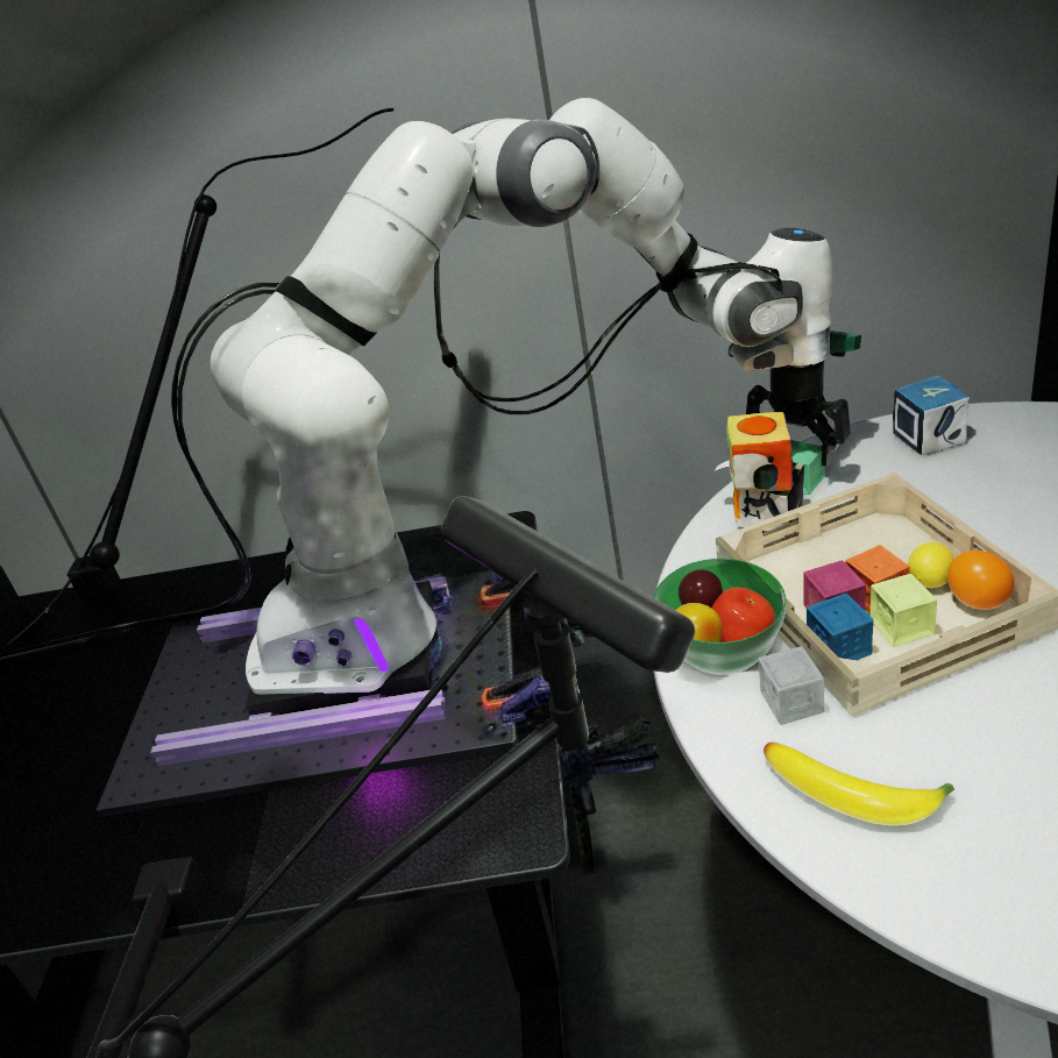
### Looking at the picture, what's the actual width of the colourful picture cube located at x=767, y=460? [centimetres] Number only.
8.1

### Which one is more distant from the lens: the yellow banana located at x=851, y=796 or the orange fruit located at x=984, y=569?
orange fruit

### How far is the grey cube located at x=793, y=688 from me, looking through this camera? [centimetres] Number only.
102.5

